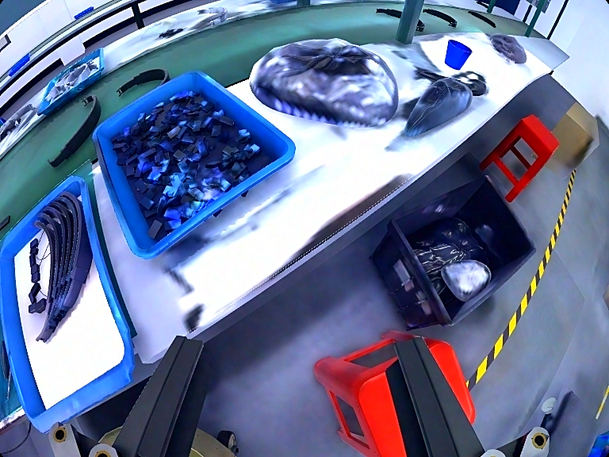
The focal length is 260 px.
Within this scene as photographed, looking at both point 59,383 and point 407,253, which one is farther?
point 407,253

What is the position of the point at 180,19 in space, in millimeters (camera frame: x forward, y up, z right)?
(751, 870, -517)

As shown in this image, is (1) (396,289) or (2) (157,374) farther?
(1) (396,289)

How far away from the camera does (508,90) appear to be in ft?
1.923

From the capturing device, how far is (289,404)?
873mm

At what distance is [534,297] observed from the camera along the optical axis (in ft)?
3.500

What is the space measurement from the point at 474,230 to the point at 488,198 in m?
0.212

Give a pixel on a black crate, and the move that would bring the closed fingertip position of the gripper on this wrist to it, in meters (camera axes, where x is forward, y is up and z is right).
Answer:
(485, 244), offset (1.001, -0.033, 0.932)

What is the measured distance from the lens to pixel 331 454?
77.3 cm

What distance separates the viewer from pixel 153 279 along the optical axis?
298 millimetres

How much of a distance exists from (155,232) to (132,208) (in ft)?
0.189

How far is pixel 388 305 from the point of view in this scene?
1.066 m

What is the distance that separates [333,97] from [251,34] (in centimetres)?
47.2

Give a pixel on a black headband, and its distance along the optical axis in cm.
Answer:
[94, 113], 43.1 cm

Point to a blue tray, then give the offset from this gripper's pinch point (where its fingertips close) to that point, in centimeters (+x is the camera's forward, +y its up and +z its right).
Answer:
(277,147), offset (24.6, 16.5, -3.6)

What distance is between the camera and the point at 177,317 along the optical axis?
0.279 metres

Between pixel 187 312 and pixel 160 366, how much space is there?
229 millimetres

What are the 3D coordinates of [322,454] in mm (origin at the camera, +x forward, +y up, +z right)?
(773, -910, 72)

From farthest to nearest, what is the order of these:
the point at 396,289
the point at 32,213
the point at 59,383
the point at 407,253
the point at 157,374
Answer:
the point at 396,289 > the point at 407,253 > the point at 32,213 > the point at 59,383 > the point at 157,374

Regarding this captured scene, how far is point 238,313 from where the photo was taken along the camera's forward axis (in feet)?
3.395
